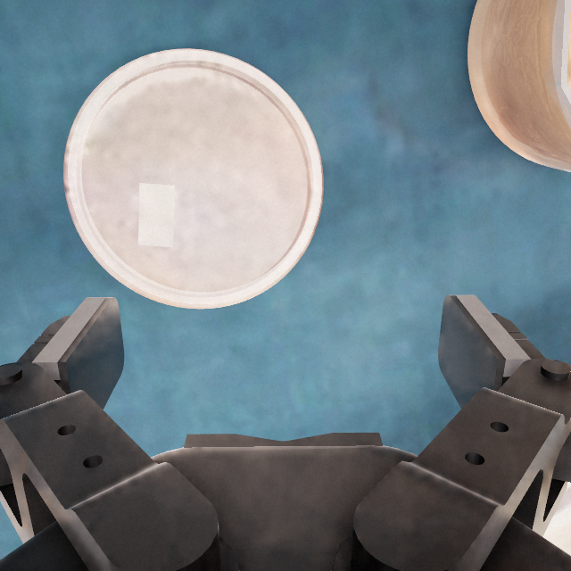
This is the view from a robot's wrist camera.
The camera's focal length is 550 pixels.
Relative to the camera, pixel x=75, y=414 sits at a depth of 8.2 cm.
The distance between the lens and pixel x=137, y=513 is 6.0 cm.
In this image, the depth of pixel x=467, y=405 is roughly 8.4 cm.
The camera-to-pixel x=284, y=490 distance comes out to 7.6 cm.
